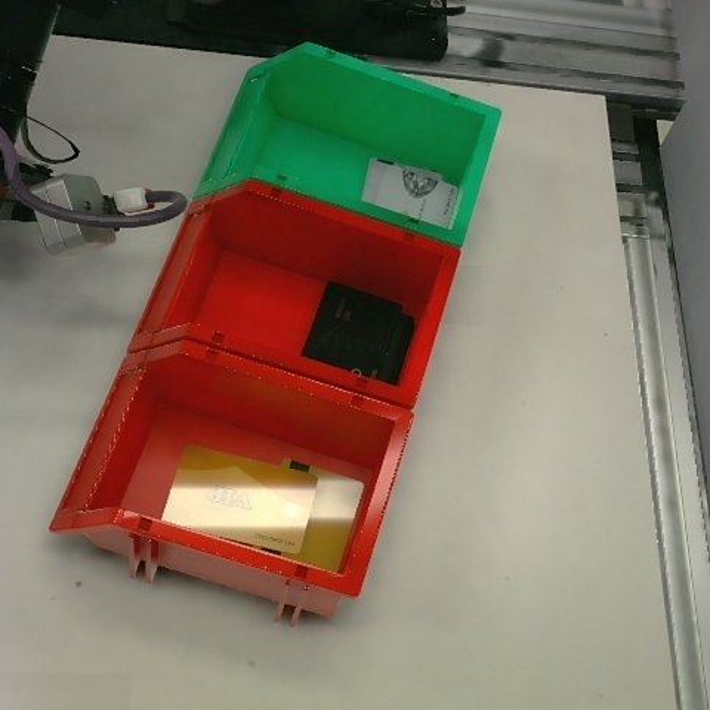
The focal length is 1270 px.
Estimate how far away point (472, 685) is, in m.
0.772
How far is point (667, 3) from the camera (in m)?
1.069
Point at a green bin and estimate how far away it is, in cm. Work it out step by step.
Position in the image: (303, 119)
Endpoints: (227, 114), (478, 189)
Size in pixels = sqrt((478 - 227)^2 + (189 - 114)^2) = 262 px
Physical size: about 18.6 cm
Distance = focal length * physical size / size in pixels = 1270 * 18.6 / 262 = 90.2 cm
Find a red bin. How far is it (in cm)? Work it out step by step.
Position in the image: (360, 432)
Endpoints: (88, 437), (380, 528)
Size in pixels = sqrt((380 - 88)^2 + (528 - 437)^2) = 306 px
Physical size: about 18.5 cm
Distance = focal length * physical size / size in pixels = 1270 * 18.5 / 306 = 76.8 cm
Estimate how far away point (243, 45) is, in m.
0.953
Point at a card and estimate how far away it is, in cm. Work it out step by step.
Position in the image: (241, 508)
Endpoints: (173, 482), (308, 516)
Size in pixels = sqrt((308 - 173)^2 + (516 - 482)^2) = 139 px
Physical size: about 8.6 cm
Distance = focal length * physical size / size in pixels = 1270 * 8.6 / 139 = 78.6 cm
